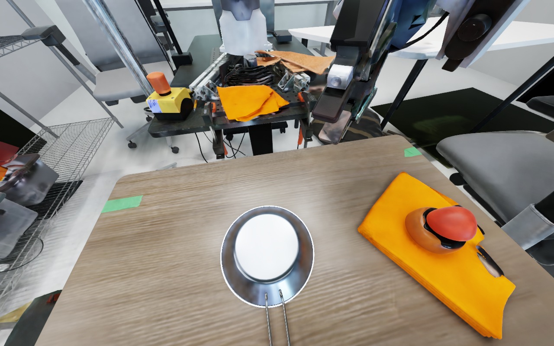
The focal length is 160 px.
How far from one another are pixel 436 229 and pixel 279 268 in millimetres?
198

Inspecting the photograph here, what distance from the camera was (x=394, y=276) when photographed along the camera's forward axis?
0.703ft

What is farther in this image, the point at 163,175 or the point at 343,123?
the point at 163,175

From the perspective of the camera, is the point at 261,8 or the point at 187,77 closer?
the point at 187,77

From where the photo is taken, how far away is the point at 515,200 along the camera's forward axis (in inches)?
19.28

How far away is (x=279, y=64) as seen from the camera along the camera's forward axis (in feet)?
1.790

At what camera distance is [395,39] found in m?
0.169

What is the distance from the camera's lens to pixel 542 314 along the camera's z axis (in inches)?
7.47

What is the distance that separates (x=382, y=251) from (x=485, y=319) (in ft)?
0.338

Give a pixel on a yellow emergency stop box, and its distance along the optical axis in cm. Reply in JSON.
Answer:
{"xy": [164, 95], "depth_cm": 40.2}

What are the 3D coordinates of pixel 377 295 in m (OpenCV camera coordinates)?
(0.126, 0.153, 0.202)

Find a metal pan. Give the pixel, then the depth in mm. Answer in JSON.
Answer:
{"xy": [251, 263], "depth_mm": 204}

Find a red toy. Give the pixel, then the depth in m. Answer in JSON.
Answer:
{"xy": [447, 227], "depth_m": 0.188}

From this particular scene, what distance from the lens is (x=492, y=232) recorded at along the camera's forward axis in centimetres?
24.9

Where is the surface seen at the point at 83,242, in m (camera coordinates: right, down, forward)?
(-1.104, 0.399, 0.926)

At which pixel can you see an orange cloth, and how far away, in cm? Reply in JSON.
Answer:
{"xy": [249, 98], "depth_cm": 45.0}

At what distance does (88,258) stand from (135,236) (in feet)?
0.194

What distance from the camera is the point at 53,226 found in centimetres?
98.6

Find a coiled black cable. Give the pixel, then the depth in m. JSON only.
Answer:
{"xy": [266, 72], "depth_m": 0.537}

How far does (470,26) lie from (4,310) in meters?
1.732

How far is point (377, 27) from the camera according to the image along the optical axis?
0.109 meters

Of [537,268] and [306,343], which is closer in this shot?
[306,343]
